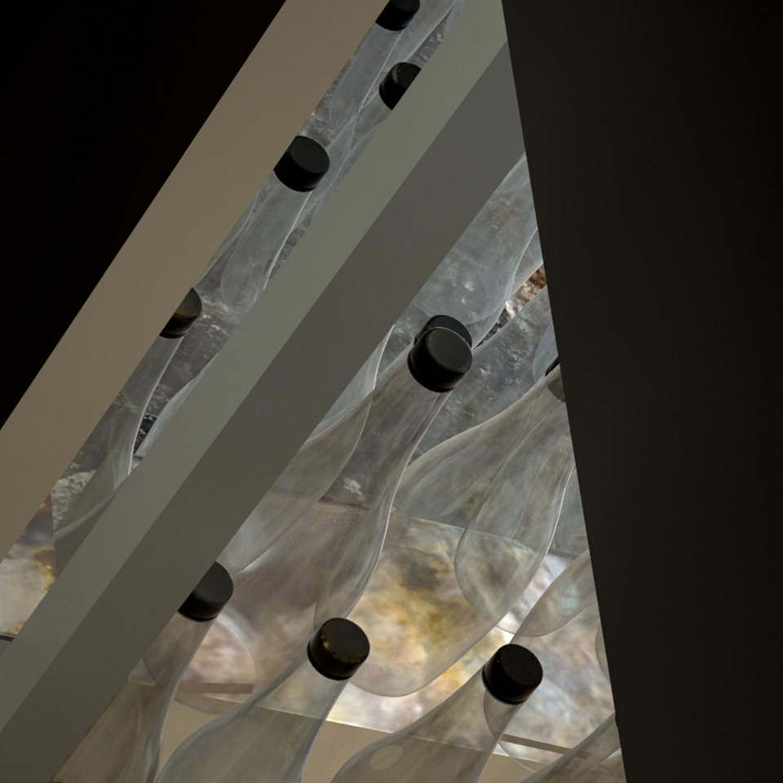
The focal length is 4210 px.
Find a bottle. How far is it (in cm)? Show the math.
Location: (485, 713)
Opposite edges: (428, 712), (478, 780)
Size in pixels = sqrt((478 - 428)**2 + (780 - 712)**2) = 84 px
Actual size ~ 4.8 cm
Depth = focal length * actual size / size in pixels = 4210 * 4.8 / 84 = 240.6 cm
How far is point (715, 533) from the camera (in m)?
1.006
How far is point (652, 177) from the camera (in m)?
1.074
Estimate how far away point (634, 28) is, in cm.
110.1
